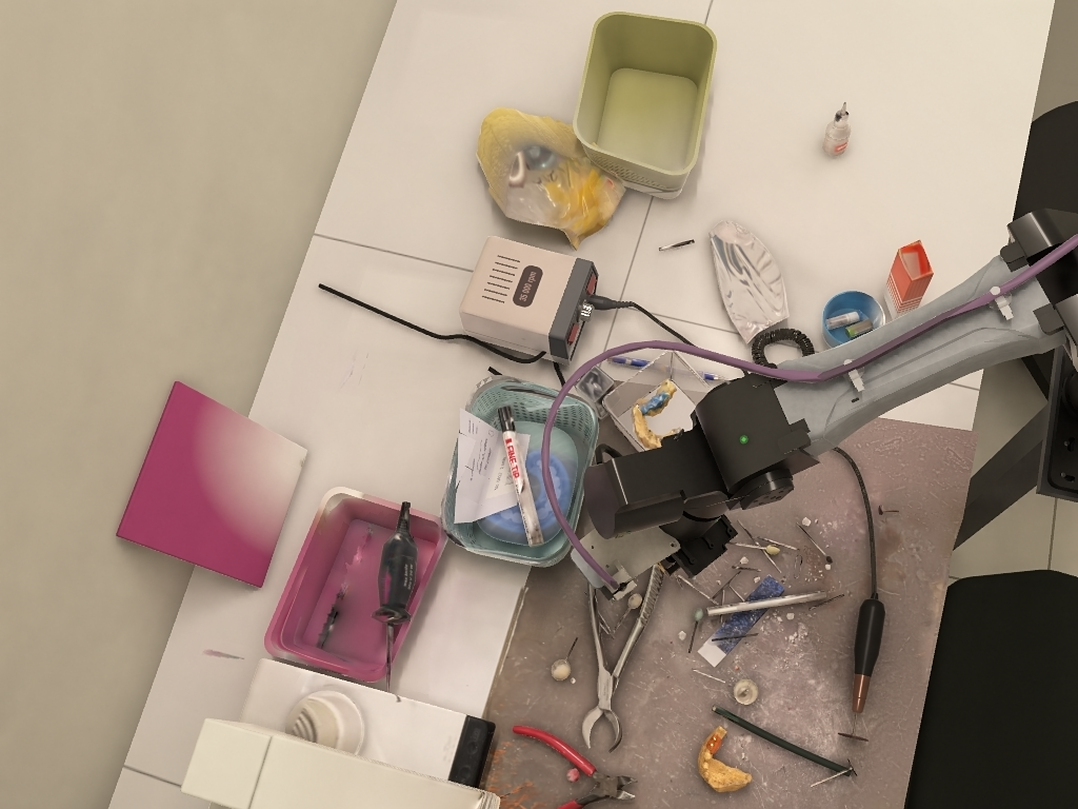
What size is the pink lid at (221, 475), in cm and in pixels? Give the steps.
True span ≈ 15.2 cm
Opposite edges: (188, 562), (244, 416)
Span in pixels = sqrt((244 - 188)^2 + (562 - 416)^2) = 156 px
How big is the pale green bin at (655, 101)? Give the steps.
True span ≈ 19.1 cm
Opposite edges: (626, 186), (657, 17)
Span in pixels = sqrt((657 - 626)^2 + (186 - 17)^2) = 172 px
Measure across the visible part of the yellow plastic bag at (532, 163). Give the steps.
True span ≈ 18.5 cm
Opposite edges: (489, 113), (593, 233)
Span in pixels = sqrt((593 - 489)^2 + (233 - 113)^2) = 159 px
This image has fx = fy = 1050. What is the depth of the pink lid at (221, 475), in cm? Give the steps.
Depth = focal length * true span / span in pixels = 1050 * 15.2 / 156 = 102.3 cm
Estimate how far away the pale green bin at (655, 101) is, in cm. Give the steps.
Depth = focal length * true span / span in pixels = 1050 * 19.1 / 172 = 116.6 cm
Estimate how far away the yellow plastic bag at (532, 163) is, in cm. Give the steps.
Depth = focal length * true span / span in pixels = 1050 * 18.5 / 159 = 122.2 cm
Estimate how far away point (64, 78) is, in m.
0.753
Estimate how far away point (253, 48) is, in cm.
100.0
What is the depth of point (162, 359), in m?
0.955
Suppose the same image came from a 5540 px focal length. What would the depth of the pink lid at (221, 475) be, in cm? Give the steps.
Depth = focal length * true span / span in pixels = 5540 * 15.2 / 156 = 539.8 cm
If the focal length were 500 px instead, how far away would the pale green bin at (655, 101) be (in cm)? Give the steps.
Depth = focal length * true span / span in pixels = 500 * 19.1 / 172 = 55.5 cm
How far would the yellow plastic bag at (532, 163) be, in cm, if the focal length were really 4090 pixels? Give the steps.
Depth = focal length * true span / span in pixels = 4090 * 18.5 / 159 = 475.9 cm
